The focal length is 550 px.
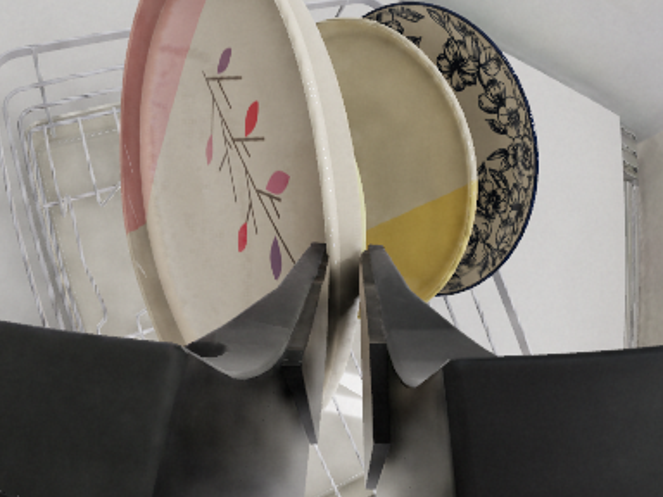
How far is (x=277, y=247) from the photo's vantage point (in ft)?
0.568

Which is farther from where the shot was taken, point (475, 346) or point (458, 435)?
point (475, 346)

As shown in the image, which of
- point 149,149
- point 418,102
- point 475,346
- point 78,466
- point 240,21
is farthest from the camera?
point 418,102

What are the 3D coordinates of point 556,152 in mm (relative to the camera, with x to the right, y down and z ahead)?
(298, -121, 670)

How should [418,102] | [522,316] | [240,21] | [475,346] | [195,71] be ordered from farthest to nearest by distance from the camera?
[522,316], [418,102], [195,71], [240,21], [475,346]

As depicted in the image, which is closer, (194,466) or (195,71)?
(194,466)

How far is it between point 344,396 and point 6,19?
47.3 cm

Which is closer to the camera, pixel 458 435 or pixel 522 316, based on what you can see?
pixel 458 435

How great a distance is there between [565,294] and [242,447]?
647 millimetres

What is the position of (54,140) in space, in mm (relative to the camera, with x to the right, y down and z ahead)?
(-235, -83, 414)

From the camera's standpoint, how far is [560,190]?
0.658 m

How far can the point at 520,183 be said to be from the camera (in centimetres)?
33.6

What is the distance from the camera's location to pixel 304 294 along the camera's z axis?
0.106m

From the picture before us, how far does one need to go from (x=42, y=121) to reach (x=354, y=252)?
1.142 feet

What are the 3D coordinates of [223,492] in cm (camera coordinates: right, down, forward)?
(-1.0, 2.2, 4.5)

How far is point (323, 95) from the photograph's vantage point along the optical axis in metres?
0.132

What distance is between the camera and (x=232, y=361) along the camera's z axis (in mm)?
67

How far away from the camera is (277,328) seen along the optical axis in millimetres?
88

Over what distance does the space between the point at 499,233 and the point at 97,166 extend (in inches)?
12.80

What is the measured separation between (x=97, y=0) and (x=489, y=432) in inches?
21.91

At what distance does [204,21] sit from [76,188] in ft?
0.922

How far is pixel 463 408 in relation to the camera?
3.2 cm

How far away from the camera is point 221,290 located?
21.8 cm
